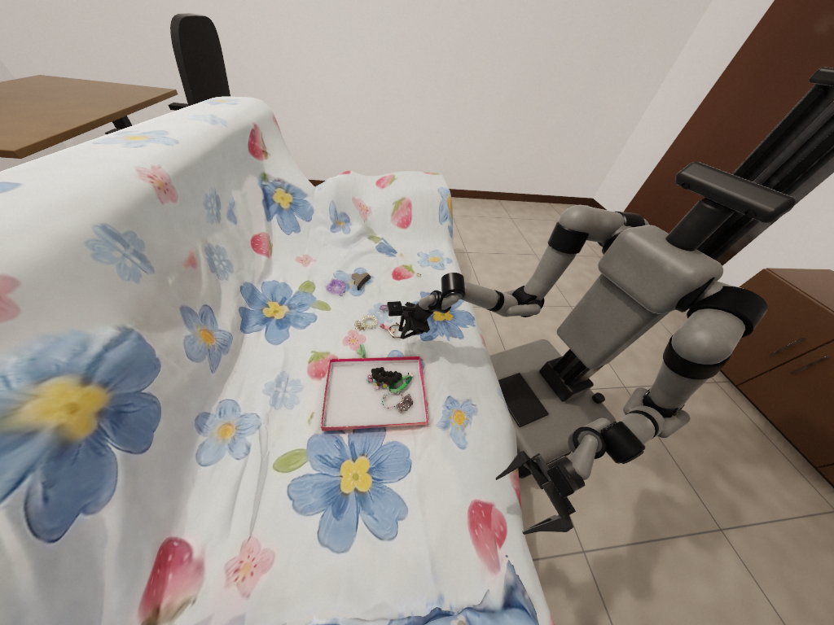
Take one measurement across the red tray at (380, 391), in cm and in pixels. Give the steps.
Actual size ≈ 30.1 cm
Edge pixels: (324, 395), (424, 389)
Size in the image = √((424 - 324)² + (395 - 389)²) = 100 px
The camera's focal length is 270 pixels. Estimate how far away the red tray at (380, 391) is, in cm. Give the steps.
Distance from the camera = focal length × actual size / size in the image = 270 × 30.1 / 100 = 81.3 cm
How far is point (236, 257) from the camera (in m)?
0.896
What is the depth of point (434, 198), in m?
1.360
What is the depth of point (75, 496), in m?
0.348
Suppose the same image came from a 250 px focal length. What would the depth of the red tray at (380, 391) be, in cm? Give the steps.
Distance from the camera = focal length × actual size / size in the image = 250 × 30.1 / 100 = 75.2 cm
